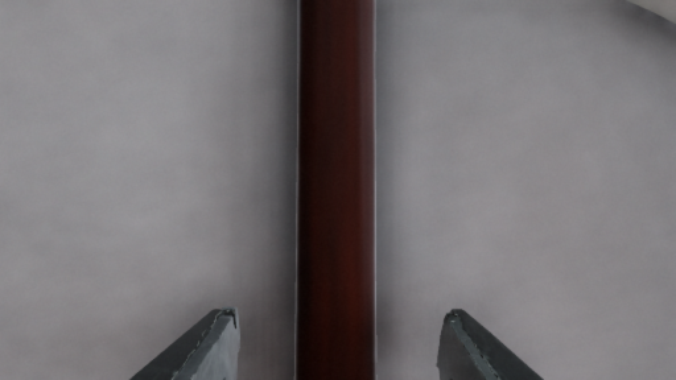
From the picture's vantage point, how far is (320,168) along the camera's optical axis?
0.087 m

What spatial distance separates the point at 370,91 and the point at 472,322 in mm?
48

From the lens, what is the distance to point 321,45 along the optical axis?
0.268ft

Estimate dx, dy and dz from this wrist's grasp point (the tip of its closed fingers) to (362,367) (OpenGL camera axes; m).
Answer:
(0.005, -0.006, 0.003)

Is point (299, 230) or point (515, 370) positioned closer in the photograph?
point (515, 370)

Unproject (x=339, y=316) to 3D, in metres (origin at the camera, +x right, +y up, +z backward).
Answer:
(0.000, -0.025, -0.093)

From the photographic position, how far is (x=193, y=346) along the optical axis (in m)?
0.079

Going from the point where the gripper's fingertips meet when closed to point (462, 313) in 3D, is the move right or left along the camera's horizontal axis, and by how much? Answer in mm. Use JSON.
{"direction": "right", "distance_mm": 26}

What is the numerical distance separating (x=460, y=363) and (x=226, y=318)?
4.5 centimetres

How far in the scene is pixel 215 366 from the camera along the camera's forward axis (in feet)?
0.267

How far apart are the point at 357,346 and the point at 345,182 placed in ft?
0.112

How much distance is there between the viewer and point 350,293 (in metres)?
0.092

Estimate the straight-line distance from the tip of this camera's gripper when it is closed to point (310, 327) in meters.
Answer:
0.008

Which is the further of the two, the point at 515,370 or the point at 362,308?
the point at 362,308

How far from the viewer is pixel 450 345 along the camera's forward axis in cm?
8.8

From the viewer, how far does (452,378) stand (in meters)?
0.086

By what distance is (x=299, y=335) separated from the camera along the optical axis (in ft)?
0.314

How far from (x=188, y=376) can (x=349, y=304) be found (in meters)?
0.035

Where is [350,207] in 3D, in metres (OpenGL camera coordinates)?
(0.002, -0.003, -0.088)

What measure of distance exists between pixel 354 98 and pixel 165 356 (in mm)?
54

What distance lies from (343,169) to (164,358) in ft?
0.145

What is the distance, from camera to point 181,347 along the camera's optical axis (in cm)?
7.9

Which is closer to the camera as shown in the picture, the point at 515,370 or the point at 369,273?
the point at 515,370

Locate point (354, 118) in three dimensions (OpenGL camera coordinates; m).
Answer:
(0.003, 0.013, -0.085)
